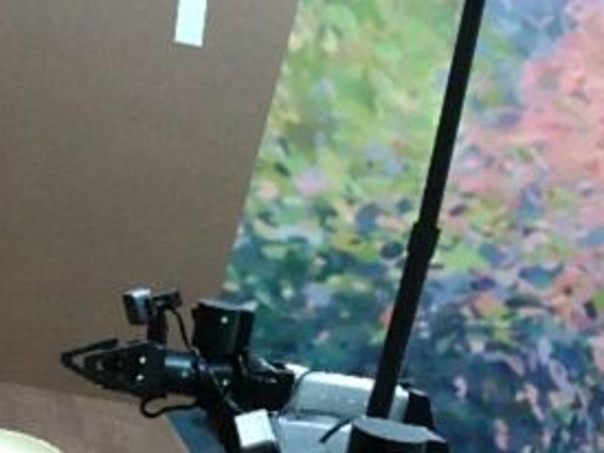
> Is the distance from the camera to pixel (x=18, y=227) smaller than the distance from the camera to pixel (x=471, y=29)? Return JSON.
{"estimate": false}
> Which sits in front relative to the camera, pixel (x=152, y=337) or pixel (x=207, y=258)? Return JSON.
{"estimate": "pixel (x=152, y=337)"}
> How long would a straight line from pixel (x=152, y=337) to pixel (x=258, y=31) be in feet? Return JSON.
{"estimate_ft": 2.6}
> Can you tell how far pixel (x=86, y=69) is from the camera in feet? Return JSON.
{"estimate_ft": 5.0}
> How far away does pixel (x=258, y=31) sit from the point where this was shot in feet? Return JSON.
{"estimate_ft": 5.3}
